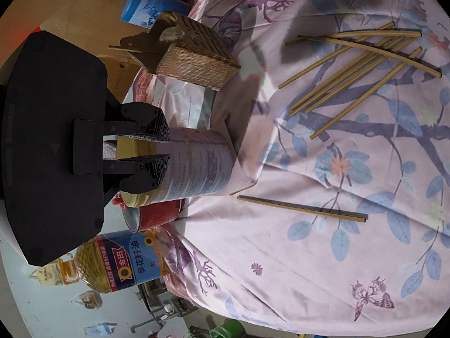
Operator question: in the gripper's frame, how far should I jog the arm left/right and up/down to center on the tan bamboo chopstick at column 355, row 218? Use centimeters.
Shift 22.5 centimeters right and 8.1 centimeters down.
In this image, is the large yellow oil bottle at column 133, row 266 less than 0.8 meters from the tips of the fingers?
Yes
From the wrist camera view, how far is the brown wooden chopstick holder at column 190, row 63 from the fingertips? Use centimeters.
roughly 15.5 centimeters
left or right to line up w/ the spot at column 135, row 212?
Left for the spot at column 135, row 212.
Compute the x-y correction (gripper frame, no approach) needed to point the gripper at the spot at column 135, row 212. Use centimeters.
You'd move 14.7 centimeters left and 12.9 centimeters down.
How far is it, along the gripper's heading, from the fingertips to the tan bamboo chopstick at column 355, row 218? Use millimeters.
Roughly 7 millimeters ahead of the tips.
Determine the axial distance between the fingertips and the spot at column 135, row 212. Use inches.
The spot at column 135, row 212: 5.2 inches.
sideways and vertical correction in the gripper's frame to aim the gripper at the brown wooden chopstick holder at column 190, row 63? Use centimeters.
Go 0.1 centimeters right and 13.7 centimeters up.
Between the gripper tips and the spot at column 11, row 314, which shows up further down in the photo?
In the photo, the spot at column 11, row 314 appears further down.
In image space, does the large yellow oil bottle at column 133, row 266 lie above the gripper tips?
No.
